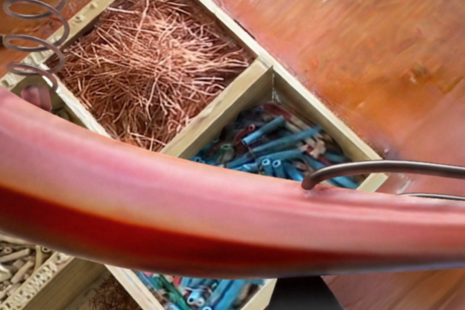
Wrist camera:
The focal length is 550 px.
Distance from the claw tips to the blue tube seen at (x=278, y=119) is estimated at 13.8 centimeters.
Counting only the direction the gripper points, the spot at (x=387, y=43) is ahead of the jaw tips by 20.5 centimeters.
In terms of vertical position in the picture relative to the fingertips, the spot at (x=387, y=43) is further up.
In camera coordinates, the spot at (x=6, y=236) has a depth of 22.6 centimeters.
